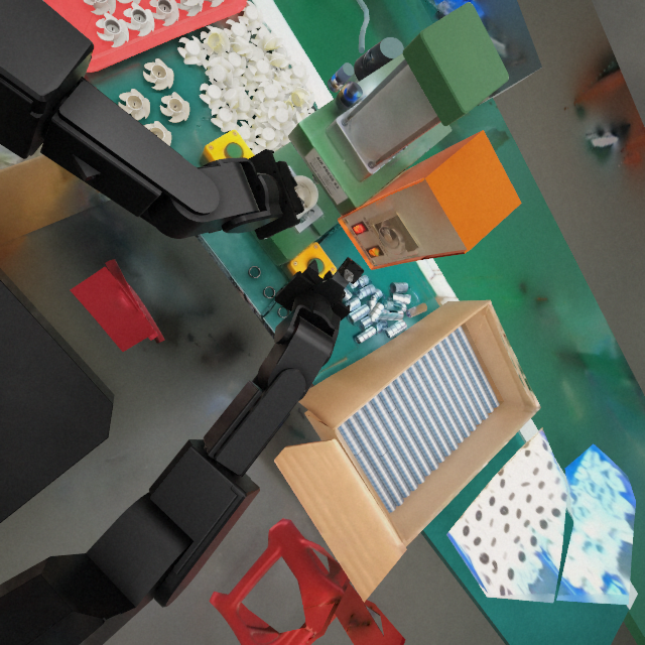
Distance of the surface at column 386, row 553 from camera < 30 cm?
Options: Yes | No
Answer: No
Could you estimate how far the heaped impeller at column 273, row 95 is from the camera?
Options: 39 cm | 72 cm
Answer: 72 cm
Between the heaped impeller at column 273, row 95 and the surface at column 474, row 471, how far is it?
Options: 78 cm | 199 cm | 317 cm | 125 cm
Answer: 78 cm
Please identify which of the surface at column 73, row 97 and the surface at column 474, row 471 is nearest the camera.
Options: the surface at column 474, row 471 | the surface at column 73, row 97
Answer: the surface at column 73, row 97
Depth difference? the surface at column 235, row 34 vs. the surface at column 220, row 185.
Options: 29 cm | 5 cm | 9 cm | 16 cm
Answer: 29 cm
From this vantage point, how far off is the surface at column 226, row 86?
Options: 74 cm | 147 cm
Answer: 74 cm
